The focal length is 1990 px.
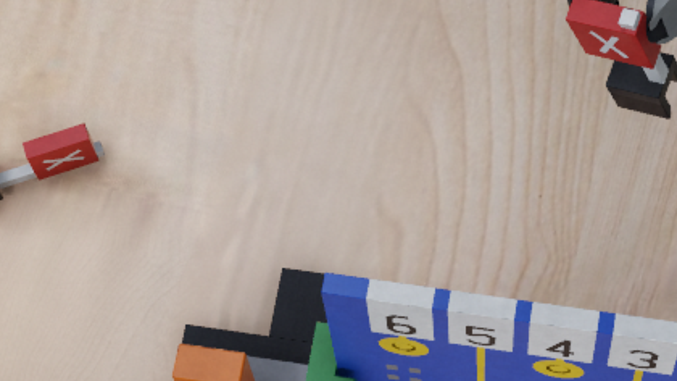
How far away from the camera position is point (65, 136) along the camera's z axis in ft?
2.700

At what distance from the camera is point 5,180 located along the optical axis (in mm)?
836

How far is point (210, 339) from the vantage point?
795 millimetres

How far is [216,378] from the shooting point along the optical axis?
2.400 ft

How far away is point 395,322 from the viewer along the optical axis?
64.2cm

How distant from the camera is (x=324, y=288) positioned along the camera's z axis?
2.065 feet

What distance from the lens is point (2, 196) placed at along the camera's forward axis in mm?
836

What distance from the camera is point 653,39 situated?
593 mm

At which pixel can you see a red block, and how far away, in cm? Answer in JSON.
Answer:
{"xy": [614, 41], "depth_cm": 59.3}
